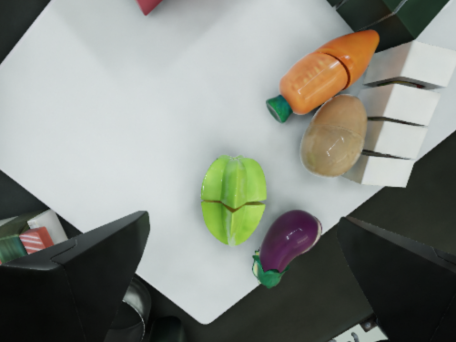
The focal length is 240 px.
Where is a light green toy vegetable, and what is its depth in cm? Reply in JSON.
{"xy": [236, 174], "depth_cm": 16.0}
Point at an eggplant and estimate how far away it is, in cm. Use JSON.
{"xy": [286, 237], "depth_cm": 19.0}
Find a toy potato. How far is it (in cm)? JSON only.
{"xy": [329, 142], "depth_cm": 15.9}
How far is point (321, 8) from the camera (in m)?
0.169
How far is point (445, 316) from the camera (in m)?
0.060
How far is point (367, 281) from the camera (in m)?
0.087
